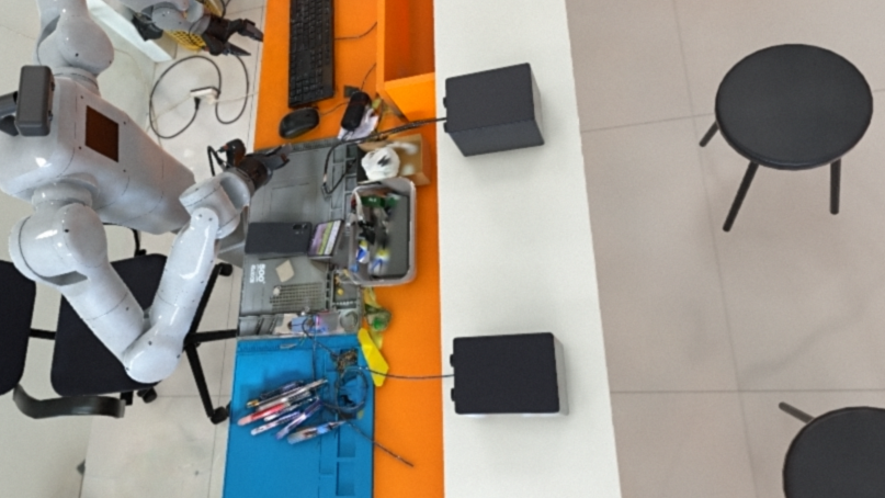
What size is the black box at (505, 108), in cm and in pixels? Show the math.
Actual size: about 17.3 cm
Endpoints: (446, 117), (541, 103)
Size in the image = sqrt((541 - 446)^2 + (117 - 103)^2) = 96 px
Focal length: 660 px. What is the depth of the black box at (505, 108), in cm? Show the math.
Depth = focal length * actual size / size in the image = 660 * 17.3 / 96 = 118.9 cm
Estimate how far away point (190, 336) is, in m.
2.224
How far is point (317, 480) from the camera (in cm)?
125.9
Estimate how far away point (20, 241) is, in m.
1.096
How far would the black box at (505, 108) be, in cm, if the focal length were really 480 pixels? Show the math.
Depth = focal length * actual size / size in the image = 480 * 17.3 / 96 = 86.5 cm
